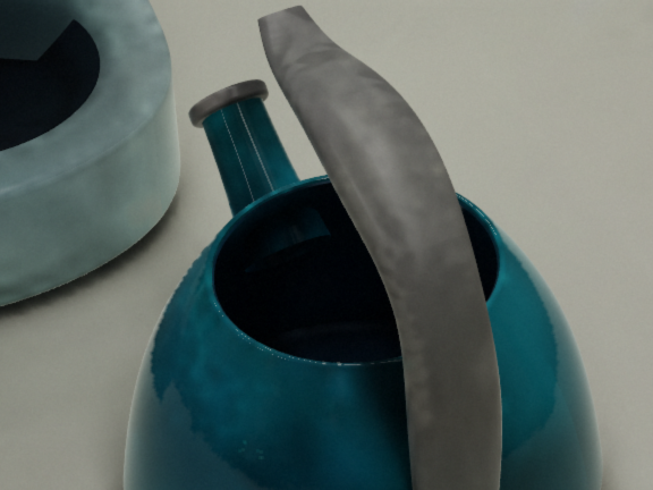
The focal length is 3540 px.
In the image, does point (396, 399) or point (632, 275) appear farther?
point (632, 275)

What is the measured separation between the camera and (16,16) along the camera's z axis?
103.5 cm

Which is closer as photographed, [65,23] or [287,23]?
[287,23]

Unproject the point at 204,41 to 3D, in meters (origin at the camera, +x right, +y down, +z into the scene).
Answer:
(-0.038, -0.063, 1.099)

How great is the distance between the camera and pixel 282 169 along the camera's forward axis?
3.063ft

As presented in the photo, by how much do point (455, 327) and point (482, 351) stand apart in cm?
1.0

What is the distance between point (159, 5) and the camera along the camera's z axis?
3.660ft

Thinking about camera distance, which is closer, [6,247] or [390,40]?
[6,247]

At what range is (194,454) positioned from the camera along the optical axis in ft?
2.894

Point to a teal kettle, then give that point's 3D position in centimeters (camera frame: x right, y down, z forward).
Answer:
(438,310), at (2.6, 1.5, 83.2)

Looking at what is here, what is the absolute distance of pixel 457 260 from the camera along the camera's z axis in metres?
0.833

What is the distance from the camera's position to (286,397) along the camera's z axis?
865 millimetres

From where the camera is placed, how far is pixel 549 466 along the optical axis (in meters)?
0.887

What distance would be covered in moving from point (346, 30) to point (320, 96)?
9.87 inches

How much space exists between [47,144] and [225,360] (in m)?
0.135

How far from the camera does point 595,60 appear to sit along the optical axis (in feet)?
3.546

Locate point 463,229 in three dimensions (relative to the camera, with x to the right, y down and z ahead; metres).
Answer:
(0.032, -0.004, 0.835)

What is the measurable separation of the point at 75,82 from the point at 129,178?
34mm
